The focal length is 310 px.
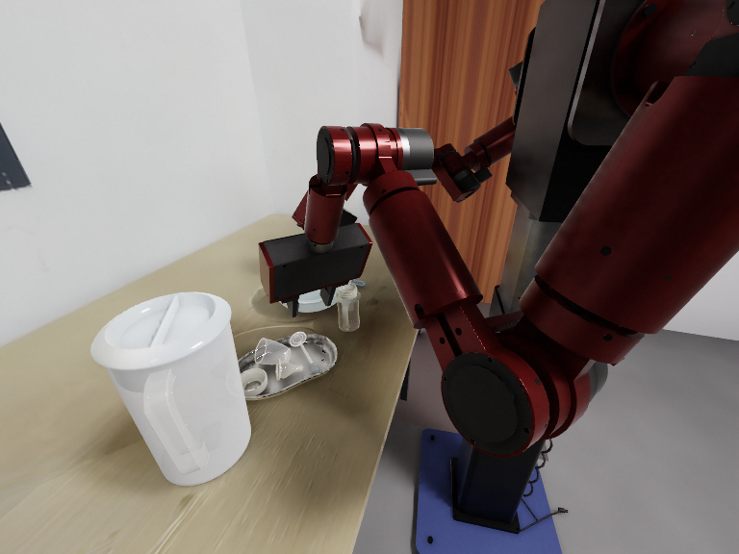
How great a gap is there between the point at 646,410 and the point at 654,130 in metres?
1.74

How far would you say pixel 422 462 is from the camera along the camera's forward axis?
1.14 metres

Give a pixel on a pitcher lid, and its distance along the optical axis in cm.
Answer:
(120, 340), 33.1 cm

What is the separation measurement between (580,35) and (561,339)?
0.40 metres

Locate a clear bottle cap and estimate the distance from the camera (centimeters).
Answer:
(265, 353), 56.0 centimeters

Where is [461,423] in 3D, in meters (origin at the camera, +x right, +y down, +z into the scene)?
(0.073, 0.117, 0.246)

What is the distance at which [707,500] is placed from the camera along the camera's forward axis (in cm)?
105.1

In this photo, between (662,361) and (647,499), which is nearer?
(647,499)

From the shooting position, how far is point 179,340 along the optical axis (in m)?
0.31

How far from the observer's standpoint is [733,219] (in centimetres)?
15.5

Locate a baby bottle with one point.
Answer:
[352, 298]

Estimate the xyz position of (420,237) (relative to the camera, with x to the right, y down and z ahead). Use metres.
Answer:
(0.042, -0.033, 0.259)

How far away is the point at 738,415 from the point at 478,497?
1340mm

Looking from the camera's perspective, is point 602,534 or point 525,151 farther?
point 602,534

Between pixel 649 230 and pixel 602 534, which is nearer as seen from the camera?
pixel 649 230

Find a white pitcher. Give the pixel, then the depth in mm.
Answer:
[191, 437], 325 mm

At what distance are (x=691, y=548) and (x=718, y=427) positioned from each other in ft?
2.07

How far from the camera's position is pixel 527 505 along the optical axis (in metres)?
1.01

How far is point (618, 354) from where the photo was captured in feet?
0.67

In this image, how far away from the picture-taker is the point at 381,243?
0.28 m

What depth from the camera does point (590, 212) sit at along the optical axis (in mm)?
194
